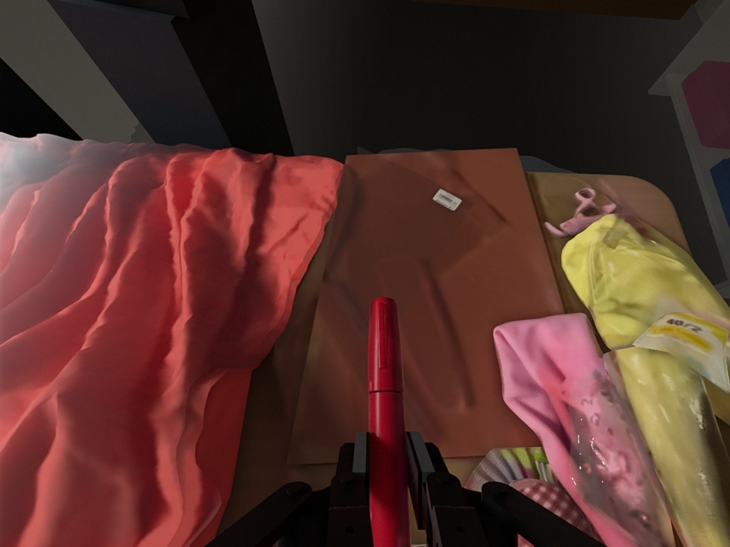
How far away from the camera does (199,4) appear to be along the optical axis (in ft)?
1.066

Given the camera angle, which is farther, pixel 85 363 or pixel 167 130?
pixel 167 130

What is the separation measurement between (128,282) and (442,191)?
287 millimetres

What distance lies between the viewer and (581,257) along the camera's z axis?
0.296 metres

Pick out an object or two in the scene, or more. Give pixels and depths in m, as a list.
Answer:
- small pink scissors (597,198): 0.341 m
- flat rectangular sheet (388,197): 0.345 m

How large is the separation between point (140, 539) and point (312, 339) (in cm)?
15.7

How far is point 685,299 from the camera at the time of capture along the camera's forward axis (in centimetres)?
25.9

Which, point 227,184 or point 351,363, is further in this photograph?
point 227,184

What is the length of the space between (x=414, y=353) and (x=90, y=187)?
0.328m

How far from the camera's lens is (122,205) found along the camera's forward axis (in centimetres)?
28.8

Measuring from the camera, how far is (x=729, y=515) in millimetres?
192

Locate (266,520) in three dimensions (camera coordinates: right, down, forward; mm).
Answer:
(-30, 75, 103)

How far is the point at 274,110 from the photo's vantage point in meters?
0.541

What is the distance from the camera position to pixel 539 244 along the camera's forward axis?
32.4 centimetres

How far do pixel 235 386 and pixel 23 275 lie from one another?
0.178m

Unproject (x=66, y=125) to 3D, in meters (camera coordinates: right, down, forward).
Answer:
(-0.709, -0.353, 0.808)

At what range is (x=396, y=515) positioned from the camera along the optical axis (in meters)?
0.148

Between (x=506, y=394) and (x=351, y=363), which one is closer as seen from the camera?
(x=506, y=394)
